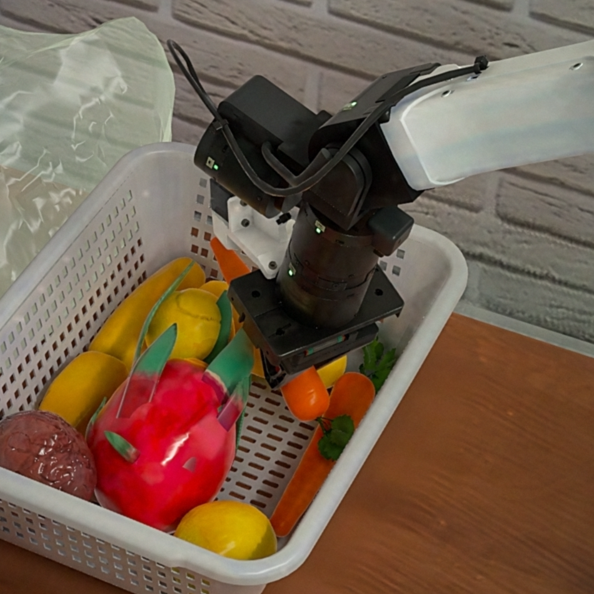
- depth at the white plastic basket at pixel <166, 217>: 5.1 feet
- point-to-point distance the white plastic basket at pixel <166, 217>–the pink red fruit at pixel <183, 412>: 0.8 feet
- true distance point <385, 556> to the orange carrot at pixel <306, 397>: 0.4 feet
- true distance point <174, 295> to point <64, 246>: 0.3 feet
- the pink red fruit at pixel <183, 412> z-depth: 4.4 feet
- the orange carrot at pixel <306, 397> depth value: 4.7 feet
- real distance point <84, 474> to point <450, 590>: 0.8 feet
